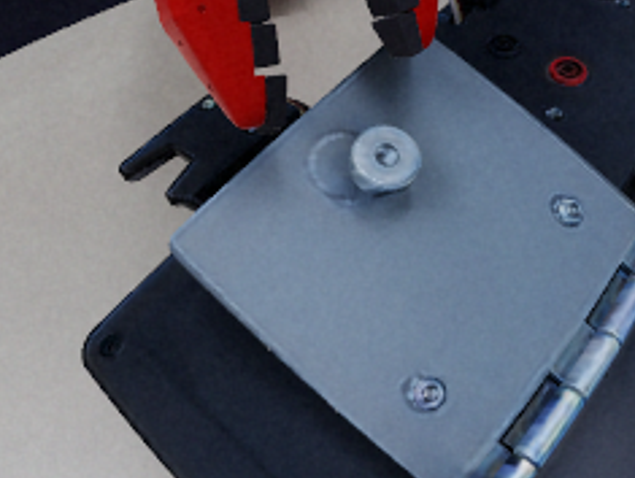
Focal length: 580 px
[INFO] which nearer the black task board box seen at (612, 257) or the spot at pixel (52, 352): the black task board box seen at (612, 257)
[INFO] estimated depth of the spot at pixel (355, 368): 11.6 centimetres
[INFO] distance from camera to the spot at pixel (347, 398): 11.4 centimetres
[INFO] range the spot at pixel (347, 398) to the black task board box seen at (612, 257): 7.1 centimetres
